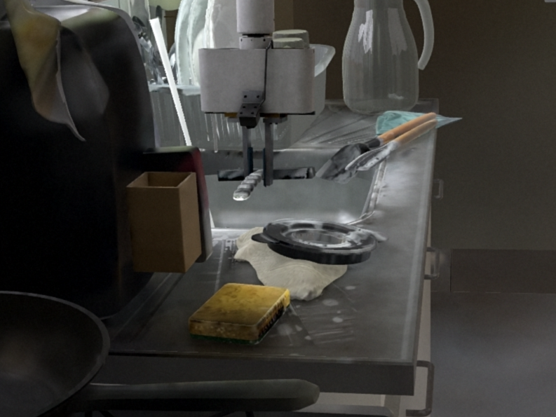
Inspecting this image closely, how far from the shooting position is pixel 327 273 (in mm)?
1061

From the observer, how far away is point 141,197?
94.1 cm

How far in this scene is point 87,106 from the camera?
89.6 cm

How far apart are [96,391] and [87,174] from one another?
0.939 ft

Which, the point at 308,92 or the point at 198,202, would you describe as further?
the point at 308,92

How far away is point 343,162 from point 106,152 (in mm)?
730

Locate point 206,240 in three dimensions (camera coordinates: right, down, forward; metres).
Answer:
(-0.074, 0.033, 1.010)

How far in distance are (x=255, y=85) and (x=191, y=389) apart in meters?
0.75

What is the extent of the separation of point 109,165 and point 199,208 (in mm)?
118

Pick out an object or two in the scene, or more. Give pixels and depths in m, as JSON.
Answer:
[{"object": "black ring", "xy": [284, 237], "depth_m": 1.103}, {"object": "dark grey squeegee", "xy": [252, 178], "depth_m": 1.355}, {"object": "clear glass jug", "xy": [374, 82], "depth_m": 1.854}, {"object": "cooking utensil", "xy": [366, 158], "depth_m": 1.538}, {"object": "black pan", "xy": [19, 393], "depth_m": 0.781}]

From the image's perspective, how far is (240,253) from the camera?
1.14 m

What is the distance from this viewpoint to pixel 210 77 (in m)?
1.36

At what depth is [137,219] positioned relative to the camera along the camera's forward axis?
949 mm

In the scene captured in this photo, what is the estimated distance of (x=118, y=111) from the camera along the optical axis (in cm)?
93.4

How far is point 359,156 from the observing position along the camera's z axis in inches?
61.73

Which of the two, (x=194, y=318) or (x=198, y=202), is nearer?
(x=194, y=318)

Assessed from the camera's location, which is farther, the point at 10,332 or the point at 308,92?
the point at 308,92

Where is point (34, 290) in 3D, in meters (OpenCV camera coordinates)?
(-0.232, 0.078, 0.930)
